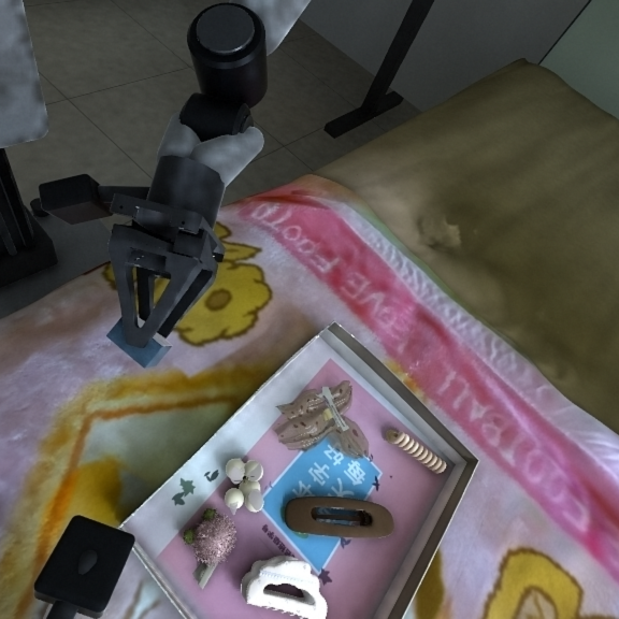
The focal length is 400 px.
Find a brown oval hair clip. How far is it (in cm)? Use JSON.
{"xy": [302, 517], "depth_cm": 39.1}
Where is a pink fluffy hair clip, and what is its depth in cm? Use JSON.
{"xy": [211, 546], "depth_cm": 34.6}
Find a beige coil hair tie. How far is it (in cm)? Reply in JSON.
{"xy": [405, 441], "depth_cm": 45.6}
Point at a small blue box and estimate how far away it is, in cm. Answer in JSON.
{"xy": [159, 344], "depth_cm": 30.0}
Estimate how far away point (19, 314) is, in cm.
46.6
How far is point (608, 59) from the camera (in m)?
1.278
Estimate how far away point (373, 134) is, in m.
1.953
